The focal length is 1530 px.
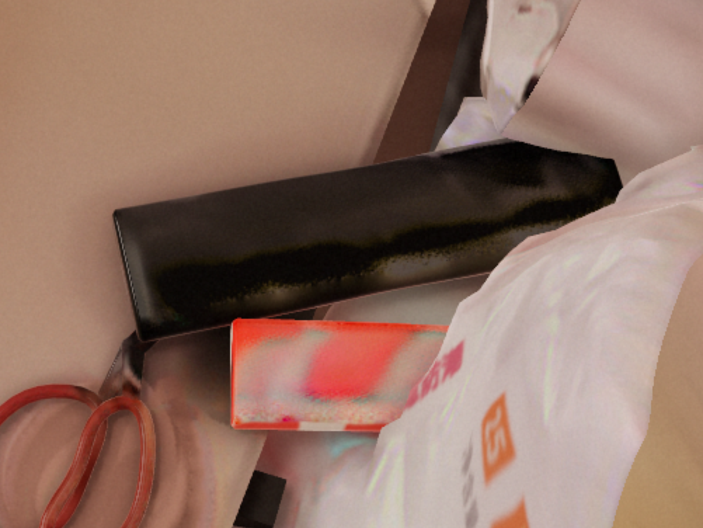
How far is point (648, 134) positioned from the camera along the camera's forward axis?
0.994m

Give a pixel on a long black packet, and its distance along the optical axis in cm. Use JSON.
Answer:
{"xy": [305, 259], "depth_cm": 94.3}

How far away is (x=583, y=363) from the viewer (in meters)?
0.711

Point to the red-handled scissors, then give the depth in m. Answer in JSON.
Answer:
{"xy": [83, 459], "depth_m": 0.895}

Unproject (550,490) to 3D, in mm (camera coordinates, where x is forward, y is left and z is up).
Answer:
(715, -91, -104)

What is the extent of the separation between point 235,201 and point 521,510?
29.7cm

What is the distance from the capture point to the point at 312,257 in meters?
0.945

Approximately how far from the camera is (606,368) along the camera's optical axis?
693mm

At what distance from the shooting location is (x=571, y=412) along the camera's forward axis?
2.313 feet

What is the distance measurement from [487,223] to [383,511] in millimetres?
200

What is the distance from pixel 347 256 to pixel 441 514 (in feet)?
0.619

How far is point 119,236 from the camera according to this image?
36.47 inches

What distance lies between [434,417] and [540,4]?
271 millimetres

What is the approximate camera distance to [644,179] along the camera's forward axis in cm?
95.7

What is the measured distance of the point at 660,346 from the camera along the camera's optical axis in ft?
2.297

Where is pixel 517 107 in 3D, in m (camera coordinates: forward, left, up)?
(0.963, -0.103, 0.098)
